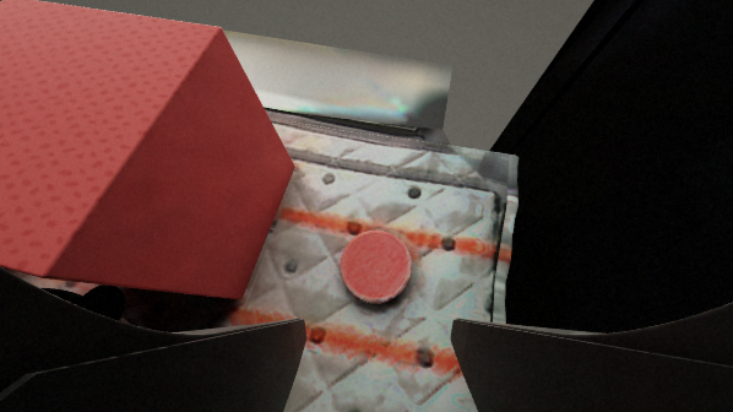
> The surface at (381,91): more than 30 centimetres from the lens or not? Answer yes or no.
No
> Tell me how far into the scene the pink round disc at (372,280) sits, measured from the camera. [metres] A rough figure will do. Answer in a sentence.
The z-distance from the camera to the pink round disc at (372,280) is 0.15 metres.
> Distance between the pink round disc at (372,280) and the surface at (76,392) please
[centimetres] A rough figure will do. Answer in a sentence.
The vector from the pink round disc at (372,280) to the surface at (76,392) has a length of 13 centimetres.
